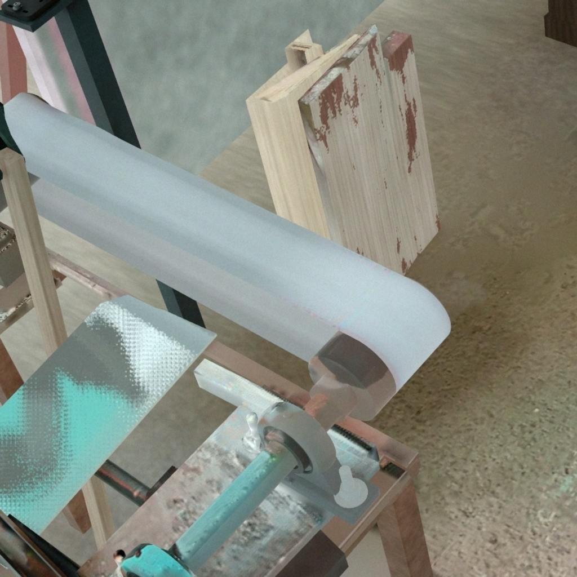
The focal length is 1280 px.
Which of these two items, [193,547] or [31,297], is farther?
[31,297]

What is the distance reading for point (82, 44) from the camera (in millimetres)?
2032

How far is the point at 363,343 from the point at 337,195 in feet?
3.188

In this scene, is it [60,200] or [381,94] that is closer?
[60,200]

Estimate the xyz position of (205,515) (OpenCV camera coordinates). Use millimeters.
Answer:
(-82, 225, 1271)

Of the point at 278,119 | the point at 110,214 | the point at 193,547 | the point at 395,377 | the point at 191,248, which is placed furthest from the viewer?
the point at 278,119

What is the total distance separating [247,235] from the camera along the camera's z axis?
1494 millimetres

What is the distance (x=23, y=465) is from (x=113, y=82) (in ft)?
2.675

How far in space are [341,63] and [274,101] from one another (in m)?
0.138

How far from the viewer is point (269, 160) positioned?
229.6 cm

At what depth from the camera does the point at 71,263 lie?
173.1 centimetres

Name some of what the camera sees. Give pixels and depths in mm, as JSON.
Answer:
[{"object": "reflective rectangular sheet", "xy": [124, 336], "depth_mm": 1613}, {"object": "paint-peeled wooden plank", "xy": [359, 179], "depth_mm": 2329}, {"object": "white sanding belt", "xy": [133, 216], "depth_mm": 1565}, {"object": "brown wooden stick", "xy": [36, 277], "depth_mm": 1653}]

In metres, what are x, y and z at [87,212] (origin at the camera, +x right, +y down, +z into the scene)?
(-0.274, -0.103, 1.738)

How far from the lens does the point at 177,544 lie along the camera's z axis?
125.3 centimetres

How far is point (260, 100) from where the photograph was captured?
7.111 ft

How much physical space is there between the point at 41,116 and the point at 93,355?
0.355m

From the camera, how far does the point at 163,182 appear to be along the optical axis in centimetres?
159.3

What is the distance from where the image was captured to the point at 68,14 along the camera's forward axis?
199.0 centimetres
